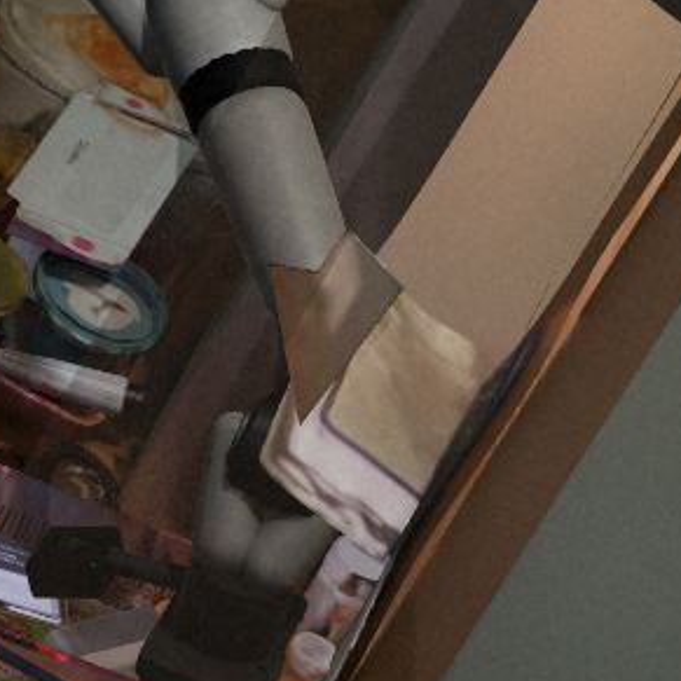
(1) From where this photo was taken, how far away is the white box at pixel (87,153)? Answer in a sentence.
Solution: The camera's distance to the white box at pixel (87,153) comes out to 3.33 metres.
(2) depth of the surface at (134,111)
Answer in a sentence.
Solution: The camera sees the surface at (134,111) at a depth of 3.38 metres.
(3) distance camera the surface at (50,263)
Answer in a sentence.
Solution: The estimated depth of the surface at (50,263) from the camera is 3.28 metres.
(4) How far away from the viewer does the surface at (90,12) sit? Answer in a sentence.
Solution: In camera coordinates, the surface at (90,12) has a depth of 3.46 metres.
